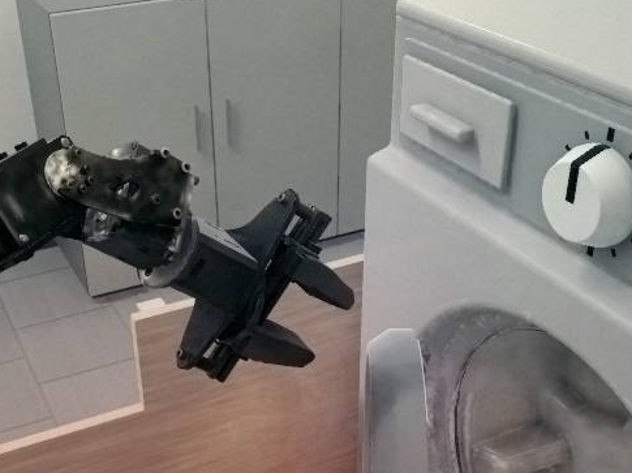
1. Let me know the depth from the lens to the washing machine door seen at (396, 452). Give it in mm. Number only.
426
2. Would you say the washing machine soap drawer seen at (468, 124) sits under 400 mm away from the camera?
no
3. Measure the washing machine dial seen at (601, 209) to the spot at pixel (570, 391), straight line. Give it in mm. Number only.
276
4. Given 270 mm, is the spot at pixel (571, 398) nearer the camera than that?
no
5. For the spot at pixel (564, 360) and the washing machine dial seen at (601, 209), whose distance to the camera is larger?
spot at pixel (564, 360)
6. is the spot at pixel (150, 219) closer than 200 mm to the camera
no
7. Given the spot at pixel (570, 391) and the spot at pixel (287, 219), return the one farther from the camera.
spot at pixel (570, 391)
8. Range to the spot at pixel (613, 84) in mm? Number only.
424
